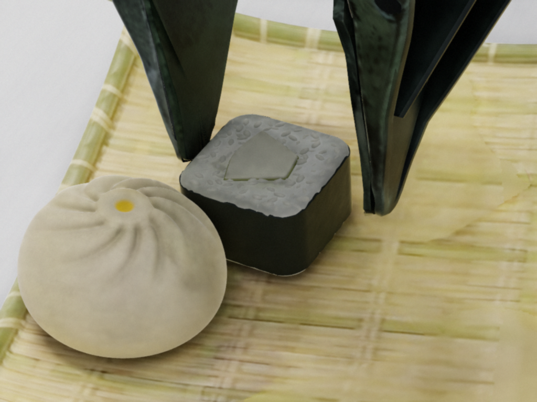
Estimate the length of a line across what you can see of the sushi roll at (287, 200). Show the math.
Actual size ≈ 5.1 cm
Opposite edges: (184, 169), (347, 218)
Apparent size = √((347 - 184)² + (218 - 169)²) = 170 px
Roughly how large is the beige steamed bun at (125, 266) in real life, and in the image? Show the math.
Actual size ≈ 5.7 cm
Opposite edges: (17, 266), (226, 266)
Apparent size = 226 - 17 = 209 px
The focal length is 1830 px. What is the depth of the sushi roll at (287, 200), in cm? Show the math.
Distance from the camera = focal length × actual size / apparent size = 1830 × 5.1 / 170 = 54.9 cm
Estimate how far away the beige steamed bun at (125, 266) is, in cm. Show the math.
Distance from the camera = focal length × actual size / apparent size = 1830 × 5.7 / 209 = 49.9 cm
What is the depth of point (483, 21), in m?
0.507
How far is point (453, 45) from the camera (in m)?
0.511
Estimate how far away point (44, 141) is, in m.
0.602
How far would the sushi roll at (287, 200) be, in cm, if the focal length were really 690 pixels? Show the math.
Distance from the camera = focal length × actual size / apparent size = 690 × 5.1 / 170 = 20.7 cm
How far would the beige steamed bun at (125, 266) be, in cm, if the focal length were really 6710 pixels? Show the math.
Distance from the camera = focal length × actual size / apparent size = 6710 × 5.7 / 209 = 183.0 cm
